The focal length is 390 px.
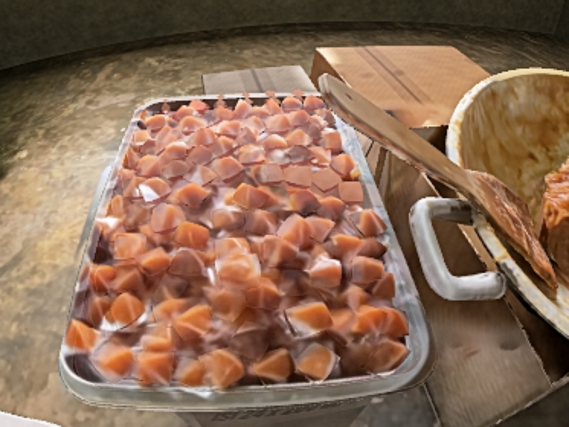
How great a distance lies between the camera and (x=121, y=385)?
8.59 inches

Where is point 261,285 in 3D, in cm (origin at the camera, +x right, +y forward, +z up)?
(-1.4, 24.6, -4.7)

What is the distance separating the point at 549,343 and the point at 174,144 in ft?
1.410

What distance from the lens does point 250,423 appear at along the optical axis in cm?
32.2

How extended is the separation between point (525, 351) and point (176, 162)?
34.1 centimetres

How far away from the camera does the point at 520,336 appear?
26.8cm

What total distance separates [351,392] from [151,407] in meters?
0.120

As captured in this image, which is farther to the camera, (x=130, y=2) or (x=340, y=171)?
(x=130, y=2)

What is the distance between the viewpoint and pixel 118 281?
26.3cm

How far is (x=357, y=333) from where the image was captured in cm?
24.3

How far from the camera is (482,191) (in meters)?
0.290

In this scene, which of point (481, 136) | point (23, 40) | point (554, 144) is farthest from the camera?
point (23, 40)

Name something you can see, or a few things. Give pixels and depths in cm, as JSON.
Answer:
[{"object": "wooden spatula", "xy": [513, 218], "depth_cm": 30.2}, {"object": "tray", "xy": [424, 351], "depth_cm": 24.2}]

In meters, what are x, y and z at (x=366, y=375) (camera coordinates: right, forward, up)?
(0.055, 0.239, -0.108)

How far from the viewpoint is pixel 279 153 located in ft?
1.107

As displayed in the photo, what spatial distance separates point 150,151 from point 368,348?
0.900ft

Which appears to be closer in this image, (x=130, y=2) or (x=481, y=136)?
(x=481, y=136)

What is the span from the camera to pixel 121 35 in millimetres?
1196
